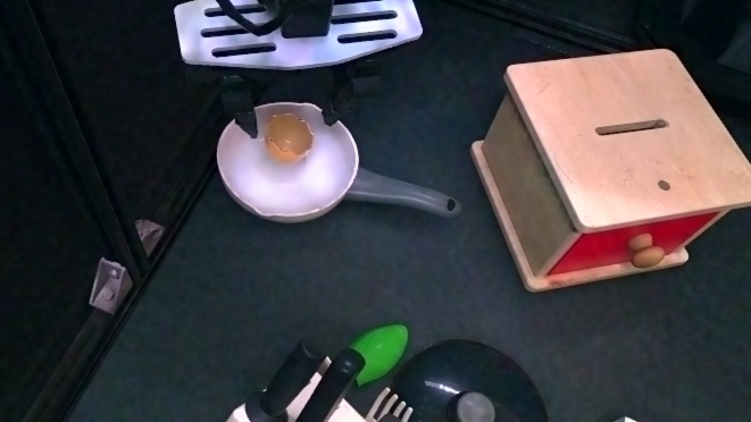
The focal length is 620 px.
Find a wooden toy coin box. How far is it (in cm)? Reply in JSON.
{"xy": [566, 213], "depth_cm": 43.8}
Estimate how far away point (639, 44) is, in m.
0.64
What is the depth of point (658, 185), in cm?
44.0
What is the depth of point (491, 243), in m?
0.53
